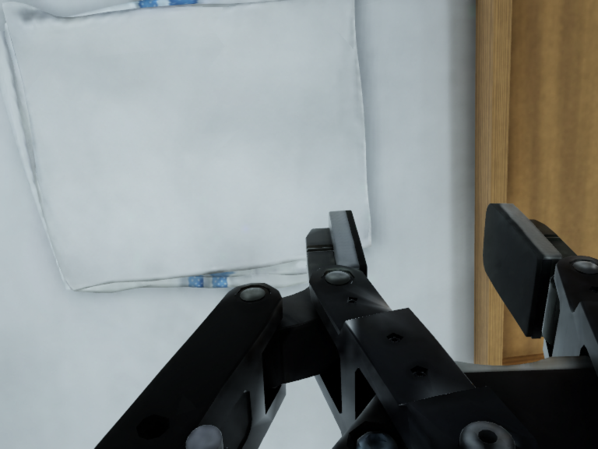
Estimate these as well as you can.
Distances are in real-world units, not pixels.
| spatial distance pixel (449, 236) to pixel (434, 40) | 10.5 cm |
| pixel (441, 422) to pixel (134, 371) dist | 30.3 cm |
| pixel (338, 121) distance to camera | 28.5 cm |
| pixel (134, 371) camera range | 34.6 cm |
| closer to viewer pixel (536, 56) vs pixel (449, 236) | pixel (536, 56) |
| pixel (318, 65) vs pixel (441, 422) farther | pixel (318, 65) |
